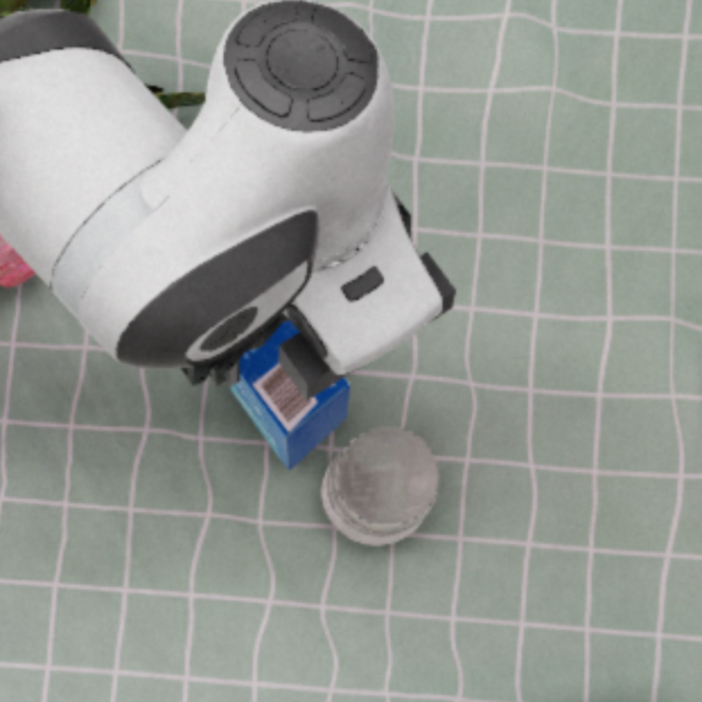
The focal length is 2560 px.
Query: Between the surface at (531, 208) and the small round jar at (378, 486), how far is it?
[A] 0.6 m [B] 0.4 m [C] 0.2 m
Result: C
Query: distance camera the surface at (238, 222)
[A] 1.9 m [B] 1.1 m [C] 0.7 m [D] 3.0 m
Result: B
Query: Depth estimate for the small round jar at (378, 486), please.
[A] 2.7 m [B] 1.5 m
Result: B
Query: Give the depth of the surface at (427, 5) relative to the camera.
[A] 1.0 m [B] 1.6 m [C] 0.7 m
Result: B
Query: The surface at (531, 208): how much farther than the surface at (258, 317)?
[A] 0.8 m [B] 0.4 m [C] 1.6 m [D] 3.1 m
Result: B
